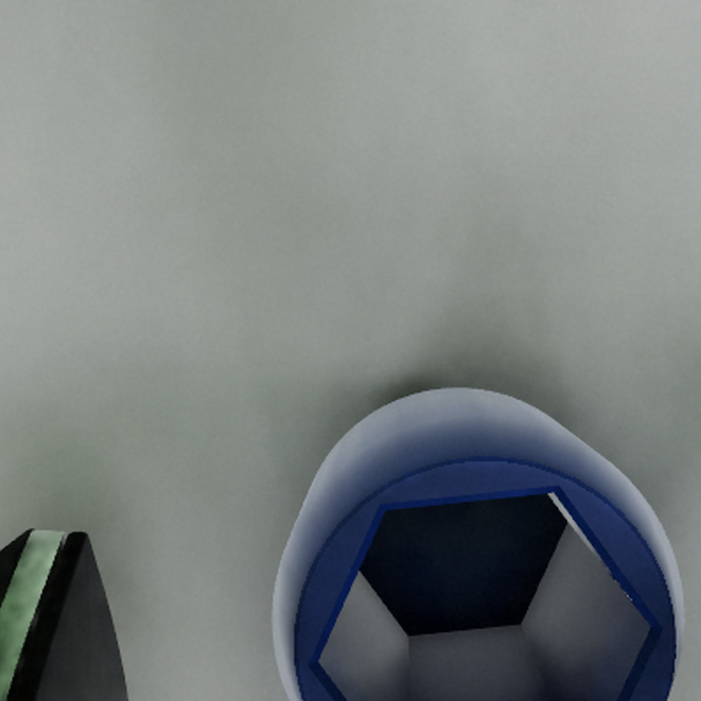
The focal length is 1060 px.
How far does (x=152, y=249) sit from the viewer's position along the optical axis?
0.479ft

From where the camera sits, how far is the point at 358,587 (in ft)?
0.453

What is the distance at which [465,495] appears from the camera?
3.85 inches

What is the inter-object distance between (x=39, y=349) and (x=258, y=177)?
3.8cm

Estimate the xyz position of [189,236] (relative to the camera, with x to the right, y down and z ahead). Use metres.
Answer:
(-0.022, -0.015, 0.146)

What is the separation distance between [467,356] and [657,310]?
2.7 centimetres

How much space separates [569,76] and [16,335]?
0.273ft

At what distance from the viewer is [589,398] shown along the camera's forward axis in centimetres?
14.5

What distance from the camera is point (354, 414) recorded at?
146 mm

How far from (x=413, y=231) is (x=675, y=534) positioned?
55 mm

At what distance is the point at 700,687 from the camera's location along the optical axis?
0.481ft

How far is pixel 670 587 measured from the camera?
0.099m

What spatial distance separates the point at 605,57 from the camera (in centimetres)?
14.2

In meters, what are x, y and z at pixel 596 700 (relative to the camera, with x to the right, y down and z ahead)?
(0.024, 0.035, 0.104)
